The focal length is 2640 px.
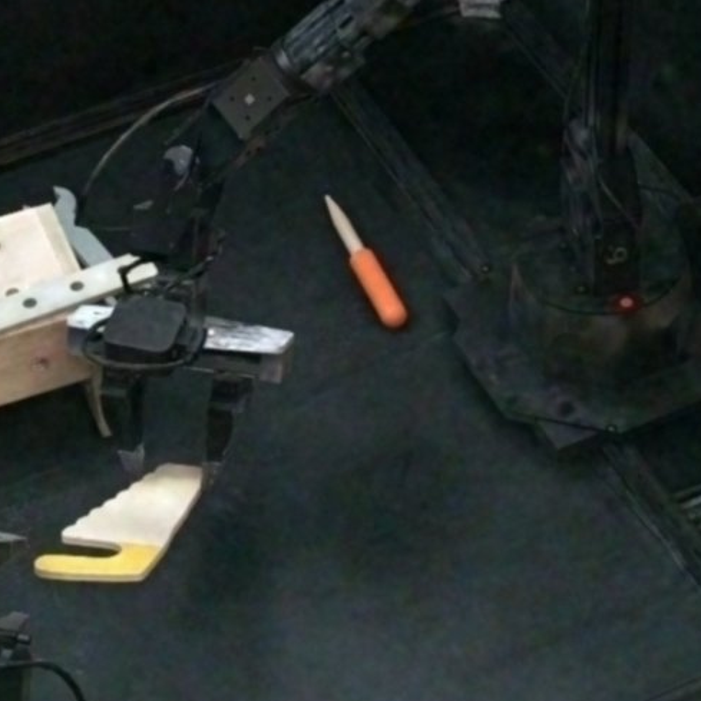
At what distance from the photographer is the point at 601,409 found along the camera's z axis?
189.3cm

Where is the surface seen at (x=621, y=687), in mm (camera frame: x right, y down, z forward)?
(180, 224, 1758)

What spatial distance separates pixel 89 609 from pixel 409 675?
0.757 feet

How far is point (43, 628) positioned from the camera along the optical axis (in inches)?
71.74

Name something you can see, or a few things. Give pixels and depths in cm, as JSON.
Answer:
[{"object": "whitish strip", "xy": [12, 313], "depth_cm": 185.2}, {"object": "screwdriver", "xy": [386, 301], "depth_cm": 200.6}, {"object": "saw", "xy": [113, 523], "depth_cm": 175.5}]

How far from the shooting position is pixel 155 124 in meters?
2.203

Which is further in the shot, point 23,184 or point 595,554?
point 23,184

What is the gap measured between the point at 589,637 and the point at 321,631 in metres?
0.182

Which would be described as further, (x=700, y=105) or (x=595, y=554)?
(x=700, y=105)

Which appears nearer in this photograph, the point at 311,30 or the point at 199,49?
the point at 311,30

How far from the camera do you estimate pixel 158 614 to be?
1.826m

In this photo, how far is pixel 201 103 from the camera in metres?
2.220

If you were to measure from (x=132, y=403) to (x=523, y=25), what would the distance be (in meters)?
0.602

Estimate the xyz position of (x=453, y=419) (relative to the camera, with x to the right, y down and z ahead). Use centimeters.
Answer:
(7.6, 5.1, 194.1)

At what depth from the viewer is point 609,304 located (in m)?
1.860

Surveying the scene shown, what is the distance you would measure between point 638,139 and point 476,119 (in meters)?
0.143

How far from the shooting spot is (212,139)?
1.729m

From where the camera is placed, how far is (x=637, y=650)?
1779 mm
